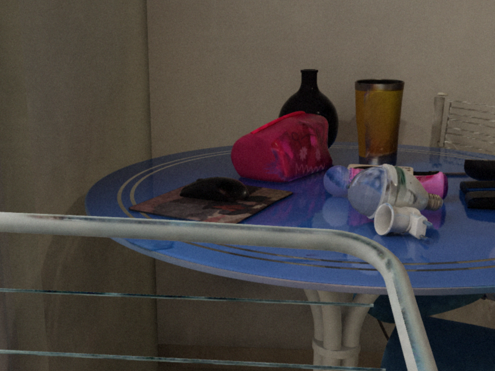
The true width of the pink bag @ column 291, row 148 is 11.5 centimetres.
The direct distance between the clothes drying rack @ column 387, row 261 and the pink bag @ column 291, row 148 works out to 72.6 centimetres.
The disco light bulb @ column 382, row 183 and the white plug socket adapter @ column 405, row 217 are 5.8 centimetres apart.
